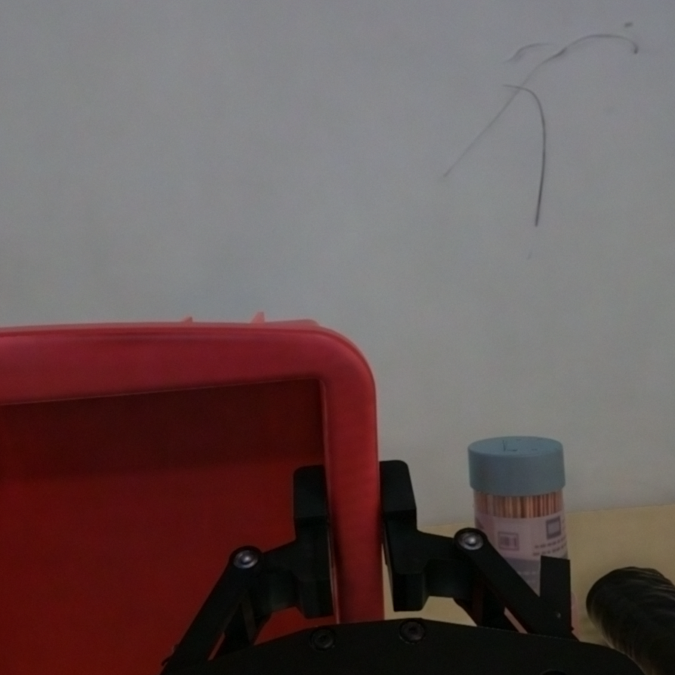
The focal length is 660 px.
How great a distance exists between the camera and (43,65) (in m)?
0.515

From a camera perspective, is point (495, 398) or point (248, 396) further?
point (495, 398)

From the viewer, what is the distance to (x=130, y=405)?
0.216 metres

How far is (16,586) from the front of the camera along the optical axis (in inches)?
9.02

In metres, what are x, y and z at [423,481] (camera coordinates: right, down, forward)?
(0.070, 0.118, 0.542)

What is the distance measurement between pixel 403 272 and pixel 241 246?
130 mm

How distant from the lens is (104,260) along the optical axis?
1.715 ft

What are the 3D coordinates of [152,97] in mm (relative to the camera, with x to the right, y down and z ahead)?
(-143, -186, 520)

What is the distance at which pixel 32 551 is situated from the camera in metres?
0.226

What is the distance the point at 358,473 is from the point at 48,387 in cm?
7.0

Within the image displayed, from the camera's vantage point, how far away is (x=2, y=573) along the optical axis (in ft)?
0.748

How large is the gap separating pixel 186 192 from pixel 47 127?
0.117 metres

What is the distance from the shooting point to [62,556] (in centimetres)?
22.7

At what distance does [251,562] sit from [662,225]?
512mm

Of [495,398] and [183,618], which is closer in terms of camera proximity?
[183,618]

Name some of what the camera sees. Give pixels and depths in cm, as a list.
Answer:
- blue cap [497,456]: 33.6 cm

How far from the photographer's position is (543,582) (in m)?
0.133

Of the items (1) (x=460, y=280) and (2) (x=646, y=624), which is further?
(1) (x=460, y=280)
